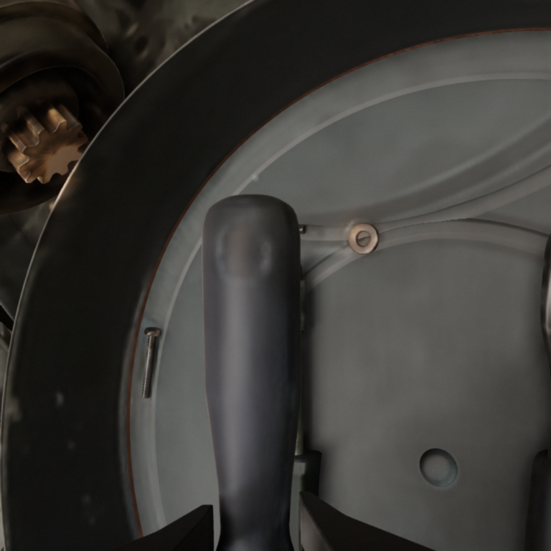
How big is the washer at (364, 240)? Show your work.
Real size ≈ 1.2 cm
Endpoints: (364, 222), (364, 254)
Size in the image = 254 − 222 = 32 px
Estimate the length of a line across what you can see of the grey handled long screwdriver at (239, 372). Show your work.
Real size ≈ 2.3 cm
Endpoints: (204, 373), (301, 372)
Size in the image = √((301 − 204)² + (373 − 372)²) = 97 px
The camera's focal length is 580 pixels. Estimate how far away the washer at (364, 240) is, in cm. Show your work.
Distance = focal length × real size / size in the image = 580 × 1.2 / 32 = 21.8 cm
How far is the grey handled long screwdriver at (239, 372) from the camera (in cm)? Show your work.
Distance = focal length × real size / size in the image = 580 × 2.3 / 97 = 13.8 cm
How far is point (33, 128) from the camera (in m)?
0.22
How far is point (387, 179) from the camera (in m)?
0.22
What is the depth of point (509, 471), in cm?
19.5
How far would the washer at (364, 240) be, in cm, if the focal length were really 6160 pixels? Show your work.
Distance = focal length × real size / size in the image = 6160 × 1.2 / 32 = 231.0 cm
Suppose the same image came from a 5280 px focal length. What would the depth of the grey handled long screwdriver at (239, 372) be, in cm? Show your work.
Distance = focal length × real size / size in the image = 5280 × 2.3 / 97 = 125.2 cm
